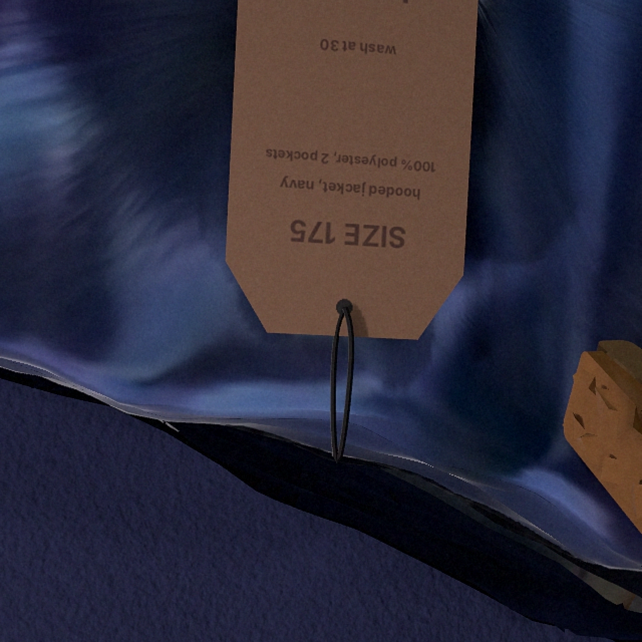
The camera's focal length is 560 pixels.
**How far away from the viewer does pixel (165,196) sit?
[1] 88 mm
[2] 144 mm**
[2]

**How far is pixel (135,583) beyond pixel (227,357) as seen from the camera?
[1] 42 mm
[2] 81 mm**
[1]

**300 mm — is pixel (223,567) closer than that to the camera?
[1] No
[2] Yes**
[2]

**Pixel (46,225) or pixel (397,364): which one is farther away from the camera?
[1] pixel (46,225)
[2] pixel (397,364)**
[2]

